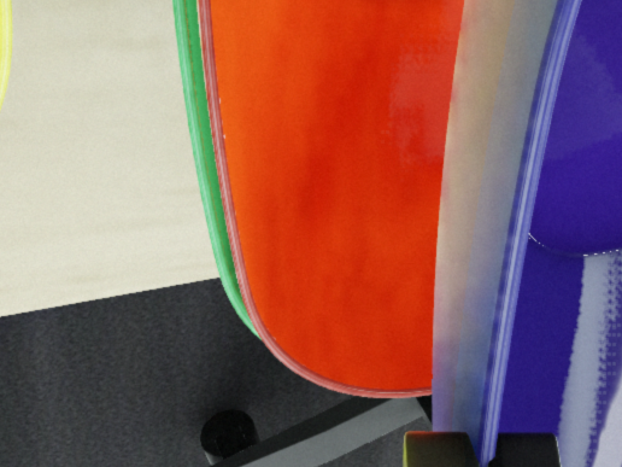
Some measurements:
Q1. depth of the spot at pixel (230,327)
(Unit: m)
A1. About 1.643 metres.

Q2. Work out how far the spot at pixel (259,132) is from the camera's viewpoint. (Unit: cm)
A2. The camera is 26.3 centimetres from the spot at pixel (259,132).

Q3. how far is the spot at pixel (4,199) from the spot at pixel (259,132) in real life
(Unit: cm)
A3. 8.7 centimetres

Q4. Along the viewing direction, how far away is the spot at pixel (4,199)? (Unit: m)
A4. Approximately 0.321 metres.

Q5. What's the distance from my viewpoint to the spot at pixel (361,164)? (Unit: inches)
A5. 11.5 inches or so.

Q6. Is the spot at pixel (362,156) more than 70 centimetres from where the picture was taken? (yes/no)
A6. no

